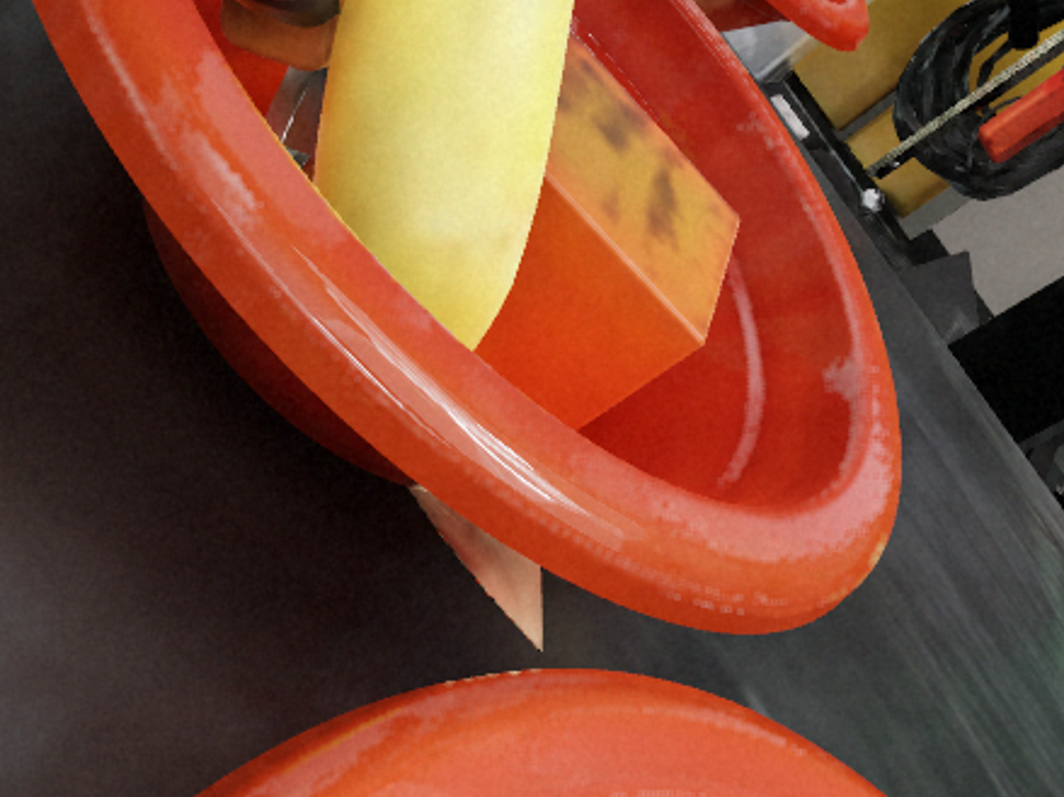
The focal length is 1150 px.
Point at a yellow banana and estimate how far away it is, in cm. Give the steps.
Location: (393, 110)
Endpoints: (337, 29), (562, 69)
Apparent span = √((562 − 337)² + (69 − 29)²) = 229 px
Physical span ≈ 2.8 cm
Distance from the camera = focal length × physical span ÷ apparent span = 1150 × 2.8 ÷ 229 = 14.1 cm
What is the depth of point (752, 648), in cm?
23.1
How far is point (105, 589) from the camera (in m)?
0.137
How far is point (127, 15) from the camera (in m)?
0.112
